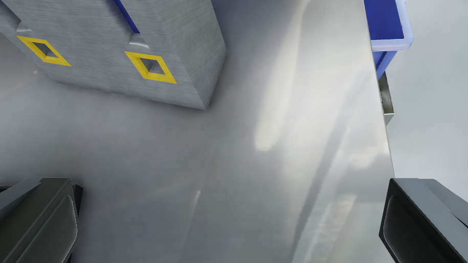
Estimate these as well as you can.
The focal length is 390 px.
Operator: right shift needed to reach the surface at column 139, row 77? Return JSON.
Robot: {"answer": false}
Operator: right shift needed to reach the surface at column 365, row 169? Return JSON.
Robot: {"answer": true}
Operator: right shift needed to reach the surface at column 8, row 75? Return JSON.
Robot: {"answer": false}
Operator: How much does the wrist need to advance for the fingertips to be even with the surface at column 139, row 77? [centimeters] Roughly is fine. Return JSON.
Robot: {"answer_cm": 24}
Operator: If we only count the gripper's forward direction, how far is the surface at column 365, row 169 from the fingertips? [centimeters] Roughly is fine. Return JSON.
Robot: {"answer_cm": 18}
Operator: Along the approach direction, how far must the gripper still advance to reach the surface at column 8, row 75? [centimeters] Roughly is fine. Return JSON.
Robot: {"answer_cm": 33}
